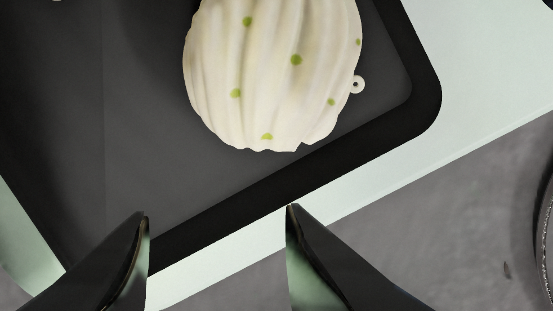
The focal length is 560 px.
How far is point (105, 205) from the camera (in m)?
0.199
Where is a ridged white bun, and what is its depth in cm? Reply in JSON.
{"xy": [272, 80], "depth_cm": 15.1}
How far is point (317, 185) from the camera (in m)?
0.190
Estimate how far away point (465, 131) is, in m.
0.183
